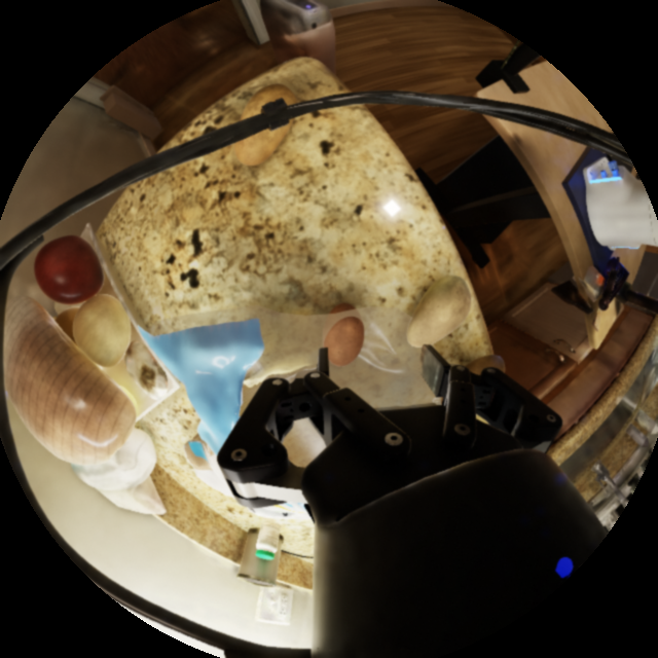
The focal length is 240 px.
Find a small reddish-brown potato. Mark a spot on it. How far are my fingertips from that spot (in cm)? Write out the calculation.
Where the fingertips would meet: pixel (374, 355), depth ≈ 16.9 cm
Small reddish-brown potato: pixel (343, 337), depth ≈ 21.6 cm
Forward = object depth − fingertip depth = 21.6 − 16.9 = 4.7 cm
Right of the fingertips ≈ -1.9 cm
Down from the fingertips ≈ -1.1 cm
Total distance = √(forward² + right² + down²) = √(4.7² + (-1.9)² + (-1.1)²) = 5.2 cm
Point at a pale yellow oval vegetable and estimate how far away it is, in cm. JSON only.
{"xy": [108, 322], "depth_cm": 19.0}
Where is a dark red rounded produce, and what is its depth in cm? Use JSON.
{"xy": [67, 281], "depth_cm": 15.0}
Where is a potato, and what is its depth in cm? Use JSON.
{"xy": [442, 315], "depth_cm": 20.0}
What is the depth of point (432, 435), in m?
0.075
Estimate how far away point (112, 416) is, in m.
0.171
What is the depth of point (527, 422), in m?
0.068
